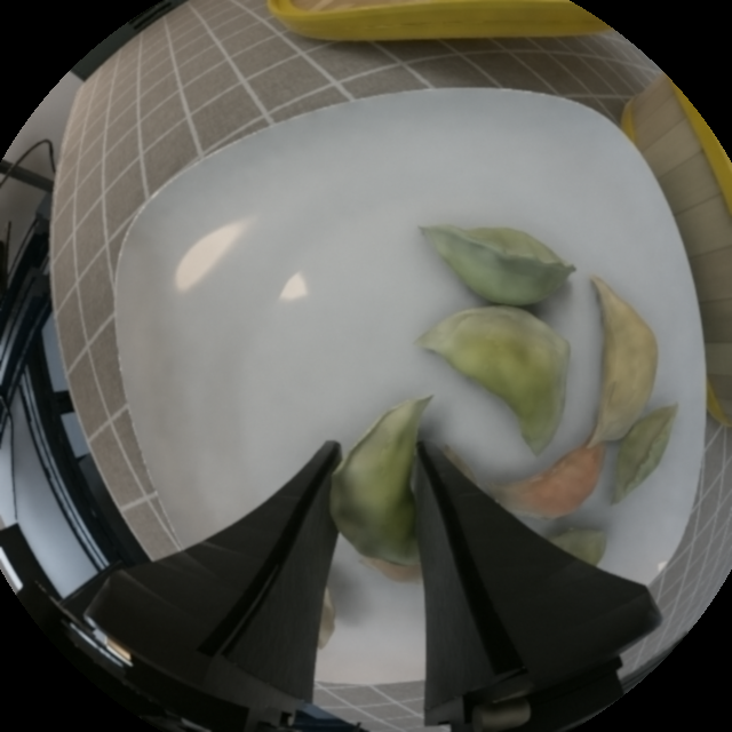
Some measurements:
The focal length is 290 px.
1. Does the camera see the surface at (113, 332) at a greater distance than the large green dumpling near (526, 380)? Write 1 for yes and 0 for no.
1
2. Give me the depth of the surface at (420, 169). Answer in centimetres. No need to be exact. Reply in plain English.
Along the camera's viewing axis, the surface at (420, 169) is 9 cm out.
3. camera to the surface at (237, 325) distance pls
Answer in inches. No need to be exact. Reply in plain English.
The z-distance from the camera to the surface at (237, 325) is 4 in.
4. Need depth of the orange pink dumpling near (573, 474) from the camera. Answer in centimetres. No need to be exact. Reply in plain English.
The orange pink dumpling near (573, 474) is at a depth of 8 cm.
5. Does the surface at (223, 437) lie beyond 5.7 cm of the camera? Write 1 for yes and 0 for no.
1
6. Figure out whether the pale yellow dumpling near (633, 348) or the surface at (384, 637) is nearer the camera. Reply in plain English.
Between the surface at (384, 637) and the pale yellow dumpling near (633, 348), the one more in the foreground is the pale yellow dumpling near (633, 348).
